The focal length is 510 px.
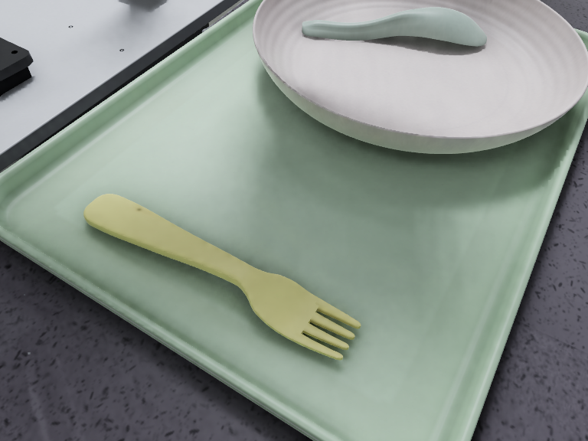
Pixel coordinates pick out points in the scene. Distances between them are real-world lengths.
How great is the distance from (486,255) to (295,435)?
0.435 ft

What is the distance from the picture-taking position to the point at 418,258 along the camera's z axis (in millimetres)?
257

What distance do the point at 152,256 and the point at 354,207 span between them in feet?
0.360

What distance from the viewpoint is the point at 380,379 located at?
215 mm

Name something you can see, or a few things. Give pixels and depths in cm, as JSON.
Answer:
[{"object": "yellow fork", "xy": [265, 294], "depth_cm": 22.7}, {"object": "pale green spoon", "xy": [462, 28], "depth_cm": 36.8}]

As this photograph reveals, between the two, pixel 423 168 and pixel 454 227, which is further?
pixel 423 168

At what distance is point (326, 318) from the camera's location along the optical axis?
0.751 ft

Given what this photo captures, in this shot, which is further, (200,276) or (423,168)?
(423,168)

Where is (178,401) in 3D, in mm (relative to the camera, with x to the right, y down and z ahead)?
(-48, 75, 209)

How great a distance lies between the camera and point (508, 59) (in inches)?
14.60

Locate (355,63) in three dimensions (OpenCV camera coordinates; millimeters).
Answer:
(44, -111, 360)

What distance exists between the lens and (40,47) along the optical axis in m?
0.543

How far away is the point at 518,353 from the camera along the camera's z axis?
0.750ft

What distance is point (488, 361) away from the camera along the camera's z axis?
21.0 centimetres

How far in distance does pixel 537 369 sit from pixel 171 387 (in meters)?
0.159

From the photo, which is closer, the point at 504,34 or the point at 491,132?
the point at 491,132

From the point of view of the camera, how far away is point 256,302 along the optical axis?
22.4 cm

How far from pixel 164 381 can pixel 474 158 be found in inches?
8.50
